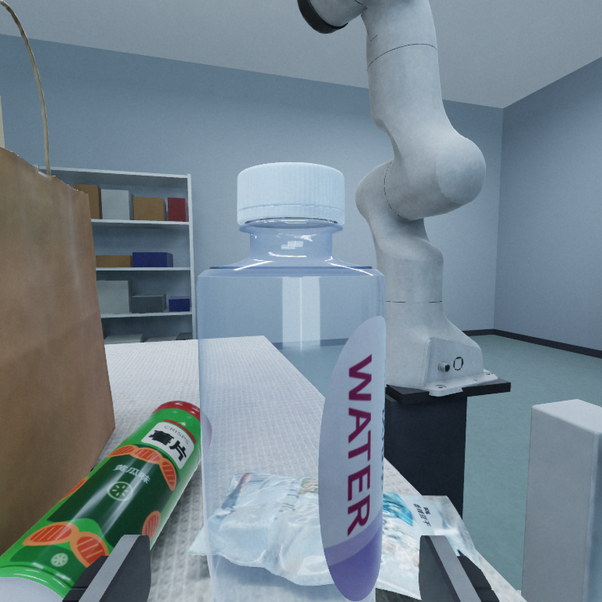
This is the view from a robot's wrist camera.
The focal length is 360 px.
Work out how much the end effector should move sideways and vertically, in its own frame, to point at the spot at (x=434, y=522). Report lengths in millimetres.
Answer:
108 mm to the right, 103 mm down
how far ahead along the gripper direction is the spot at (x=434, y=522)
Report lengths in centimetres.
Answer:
14.7 cm
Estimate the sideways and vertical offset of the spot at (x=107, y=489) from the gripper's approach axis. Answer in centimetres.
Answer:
11.6 cm to the left, 4.6 cm down
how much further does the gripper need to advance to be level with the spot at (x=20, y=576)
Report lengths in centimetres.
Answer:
3.8 cm
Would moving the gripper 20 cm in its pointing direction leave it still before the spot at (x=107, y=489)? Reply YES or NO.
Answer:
NO
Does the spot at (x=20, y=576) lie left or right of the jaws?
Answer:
left
